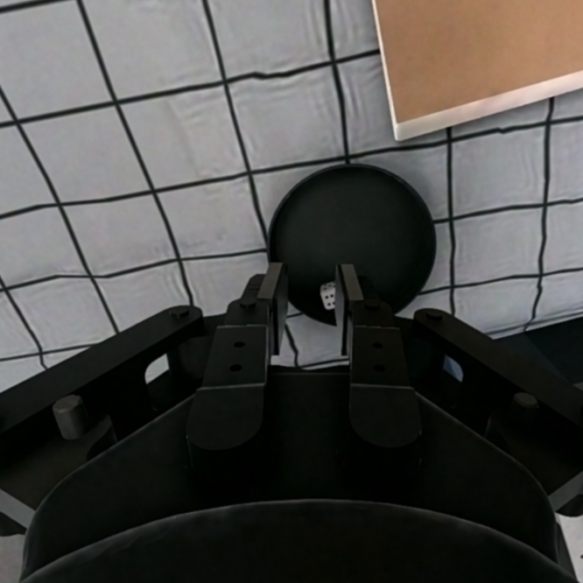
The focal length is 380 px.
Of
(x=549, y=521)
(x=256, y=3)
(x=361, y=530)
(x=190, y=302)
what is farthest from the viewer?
(x=190, y=302)

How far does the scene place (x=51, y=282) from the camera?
0.726ft

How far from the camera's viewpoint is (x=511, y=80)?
0.496ft

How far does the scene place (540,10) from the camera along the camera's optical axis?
0.141 m

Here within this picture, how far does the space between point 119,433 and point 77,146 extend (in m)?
0.148

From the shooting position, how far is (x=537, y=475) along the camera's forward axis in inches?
2.57

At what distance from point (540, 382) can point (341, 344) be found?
65mm

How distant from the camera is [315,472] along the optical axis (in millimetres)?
63

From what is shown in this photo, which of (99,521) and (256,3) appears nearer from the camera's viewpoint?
(99,521)

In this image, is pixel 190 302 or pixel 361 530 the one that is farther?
pixel 190 302

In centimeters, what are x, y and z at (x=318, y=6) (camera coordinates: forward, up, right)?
(15.8, 11.5, 1.3)

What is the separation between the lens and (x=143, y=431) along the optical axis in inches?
2.91

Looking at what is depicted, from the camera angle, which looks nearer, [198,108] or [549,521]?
[549,521]

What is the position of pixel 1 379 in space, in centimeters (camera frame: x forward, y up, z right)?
(25.1, -5.4, -16.8)

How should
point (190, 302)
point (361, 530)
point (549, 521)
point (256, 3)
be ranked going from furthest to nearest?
point (190, 302) > point (256, 3) > point (549, 521) > point (361, 530)

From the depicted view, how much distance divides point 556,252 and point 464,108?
3.66 inches

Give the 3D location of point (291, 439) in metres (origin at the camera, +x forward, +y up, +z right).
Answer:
(0.070, -0.027, 0.001)

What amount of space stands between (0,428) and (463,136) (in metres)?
0.189

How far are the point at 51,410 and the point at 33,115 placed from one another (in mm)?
160

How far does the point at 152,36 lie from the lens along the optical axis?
170 millimetres

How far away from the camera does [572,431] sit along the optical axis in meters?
0.068

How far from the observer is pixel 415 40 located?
0.493 feet

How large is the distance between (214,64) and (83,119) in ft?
0.209
